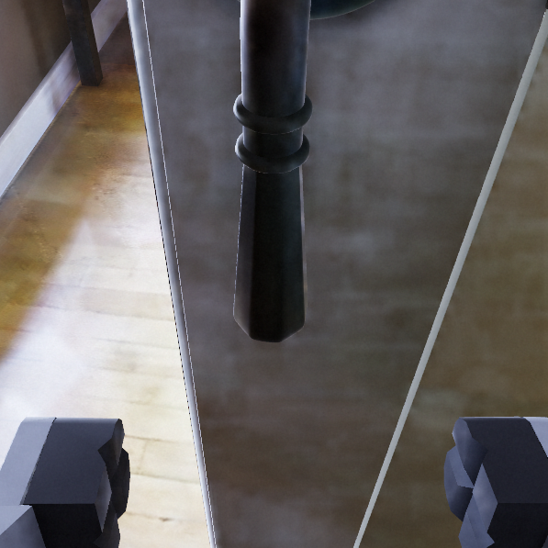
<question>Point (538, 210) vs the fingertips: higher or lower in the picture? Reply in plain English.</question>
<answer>In the picture, point (538, 210) appears higher than the fingertips.</answer>
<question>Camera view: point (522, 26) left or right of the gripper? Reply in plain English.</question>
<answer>Right, as far as I can tell.</answer>
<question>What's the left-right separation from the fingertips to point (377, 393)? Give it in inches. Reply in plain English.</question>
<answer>Best guess: 2.2 in right.</answer>
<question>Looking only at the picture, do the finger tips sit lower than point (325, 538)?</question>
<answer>No.</answer>
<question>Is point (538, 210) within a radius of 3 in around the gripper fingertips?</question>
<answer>no</answer>
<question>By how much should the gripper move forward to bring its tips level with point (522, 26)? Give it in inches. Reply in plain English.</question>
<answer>Roughly 3.9 in ahead of the tips.</answer>
